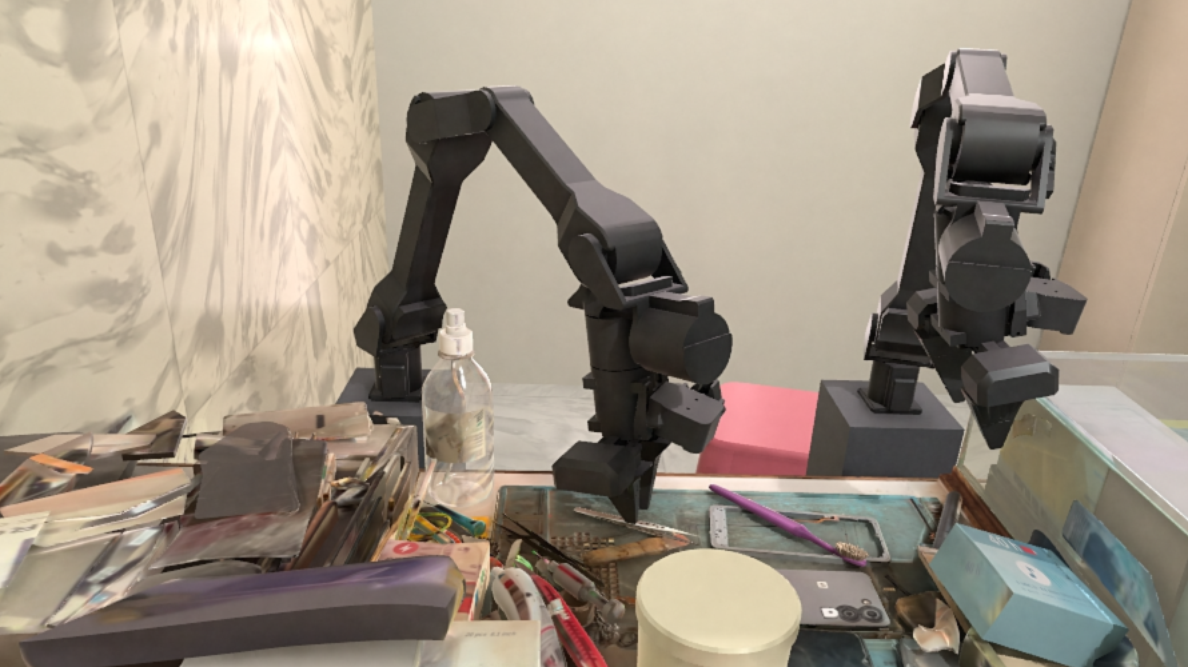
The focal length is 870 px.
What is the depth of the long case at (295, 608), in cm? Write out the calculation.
Real span ≈ 24.2 cm
Endpoints: (50, 629), (465, 595)
Apparent span = √((465 − 50)² + (629 − 595)²) = 416 px
Depth = focal length × real span ÷ apparent span = 870 × 24.2 ÷ 416 = 50.6 cm
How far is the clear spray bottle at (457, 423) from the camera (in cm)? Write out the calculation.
Real span ≈ 14.6 cm
Endpoints: (457, 360), (457, 506)
Apparent span = 506 − 360 = 146 px
Depth = focal length × real span ÷ apparent span = 870 × 14.6 ÷ 146 = 87.0 cm
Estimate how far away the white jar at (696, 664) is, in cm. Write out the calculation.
Real span ≈ 8.9 cm
Endpoints: (637, 664), (787, 664)
Apparent span = 787 − 637 = 150 px
Depth = focal length × real span ÷ apparent span = 870 × 8.9 ÷ 150 = 51.6 cm
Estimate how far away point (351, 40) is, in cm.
225.6
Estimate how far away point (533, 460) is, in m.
2.49
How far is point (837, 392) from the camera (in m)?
1.14
